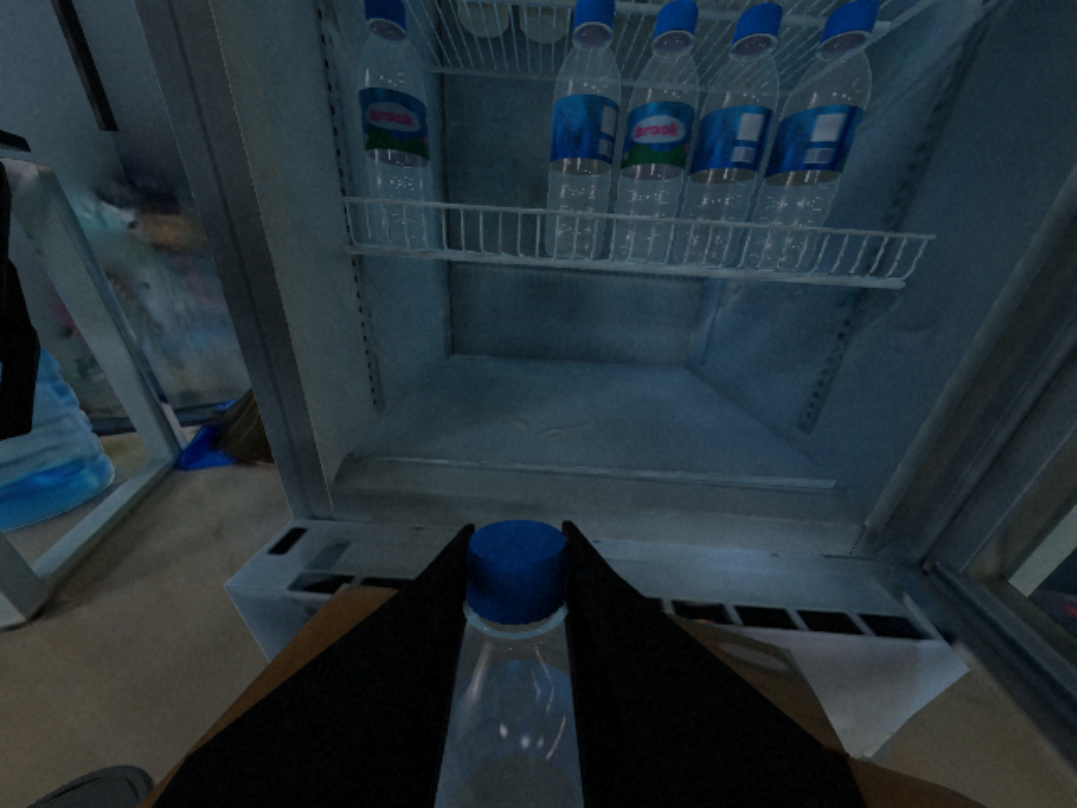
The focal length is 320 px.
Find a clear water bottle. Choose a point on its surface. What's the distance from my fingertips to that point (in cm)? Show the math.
Where the fingertips would meet: at (517, 539), depth ≈ 11.1 cm
Clear water bottle: at (392, 133), depth ≈ 26.6 cm
Ahead = object depth - fingertip depth = 26.6 - 11.1 = 15.5 cm
Right of the fingertips ≈ -11.2 cm
Down from the fingertips ≈ -26.7 cm
Distance = √(ahead² + right² + down²) = √(15.5² + (-11.2)² + (-26.7)²) = 32.8 cm
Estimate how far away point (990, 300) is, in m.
0.239
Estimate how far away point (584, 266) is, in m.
0.284
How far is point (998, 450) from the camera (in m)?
0.236
